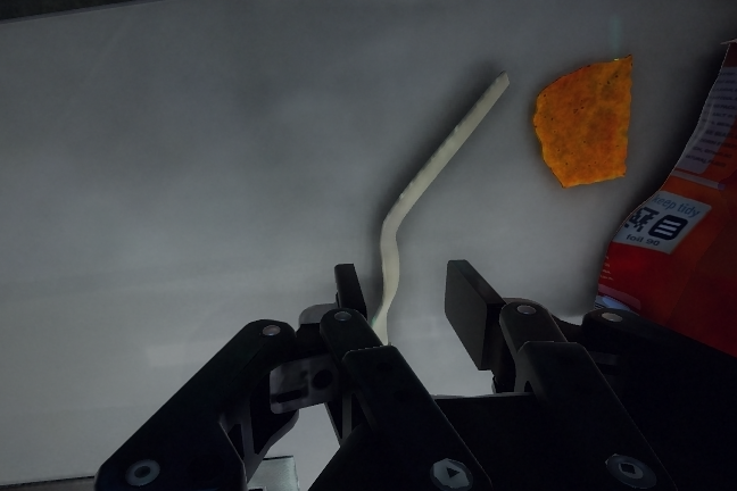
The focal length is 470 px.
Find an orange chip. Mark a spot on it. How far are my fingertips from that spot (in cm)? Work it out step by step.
Where the fingertips would meet: at (398, 286), depth: about 16.8 cm
Orange chip: at (586, 132), depth: about 17.2 cm
Ahead = object depth - fingertip depth = 17.2 - 16.8 = 0.4 cm
Right of the fingertips: about 7.0 cm
Down from the fingertips: about -5.6 cm
Total distance = sqrt(ahead^2 + right^2 + down^2) = sqrt(0.4^2 + 7.0^2 + (-5.6)^2) = 9.0 cm
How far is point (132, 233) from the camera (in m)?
0.19
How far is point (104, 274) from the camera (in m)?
0.20
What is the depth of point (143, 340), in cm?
20.6
